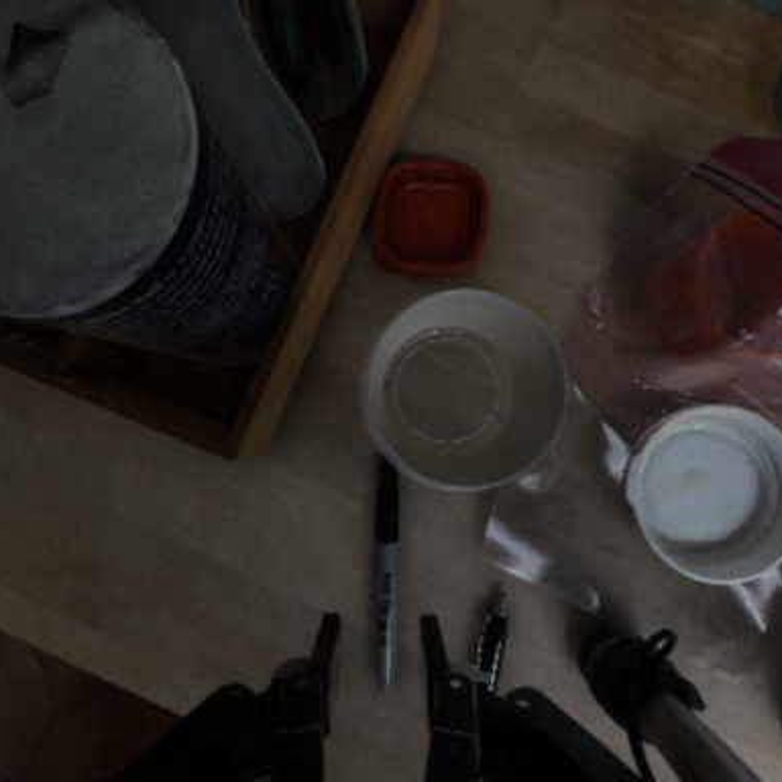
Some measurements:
[request] How far must I translate sideways so my jaws align with pixel column 573, row 127?
[A] right 116 millimetres
[B] left 116 millimetres
[reply] [A] right 116 millimetres
[request] The gripper needs to line up with the red lid seen at column 436, row 220; what side-to-side move does that take?
[A] left 32 millimetres
[B] right 32 millimetres
[reply] [B] right 32 millimetres
[request] Operator check: the translucent round container seen at column 432, row 398 left or right of TCP?
[A] right
[B] left
[reply] [A] right
[request] Measure how far the white round container seen at column 723, row 467 is from the gripper's fingertips.
[A] 67 millimetres
[B] 120 millimetres
[C] 218 millimetres
[D] 37 millimetres
[reply] [C] 218 millimetres
[request] Where does the grey marker seen at column 389, row 611 sit laterally compared with the fingertips?
[reply] Right 4 millimetres
[request] Would the gripper have to move left or right to meet pixel column 597, row 15?
[A] left
[B] right
[reply] [B] right
[request] Ignoring left-right and up-down, how far ahead of the fingers along the tool axis is the translucent round container seen at column 432, row 398?
[A] 196 millimetres
[B] 312 millimetres
[C] 78 millimetres
[D] 124 millimetres
[reply] [C] 78 millimetres
